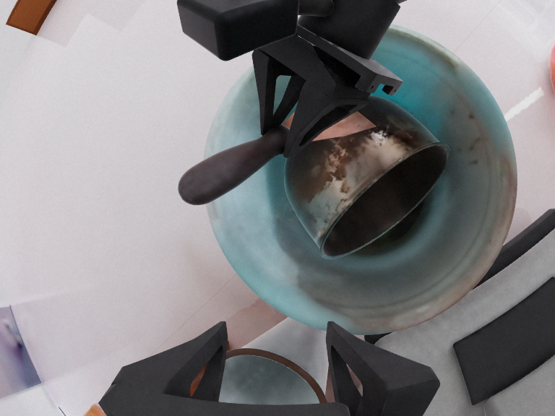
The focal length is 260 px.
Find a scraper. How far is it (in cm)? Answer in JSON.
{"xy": [213, 170], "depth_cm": 18.3}
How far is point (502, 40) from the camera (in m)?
0.389
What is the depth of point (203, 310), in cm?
68.1
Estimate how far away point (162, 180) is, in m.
0.730
